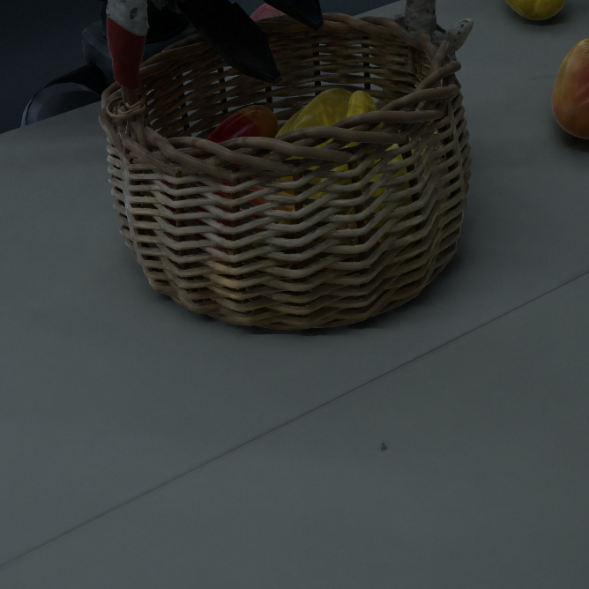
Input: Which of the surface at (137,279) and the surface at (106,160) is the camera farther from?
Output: The surface at (106,160) lies farther out.
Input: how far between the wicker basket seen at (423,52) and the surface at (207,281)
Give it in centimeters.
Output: Straight line: 18.9 cm.
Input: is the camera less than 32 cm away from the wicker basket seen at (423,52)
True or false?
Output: false
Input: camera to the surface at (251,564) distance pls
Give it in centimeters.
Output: Its depth is about 37.0 cm.
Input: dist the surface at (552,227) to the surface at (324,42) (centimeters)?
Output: Just about 18.5 cm.
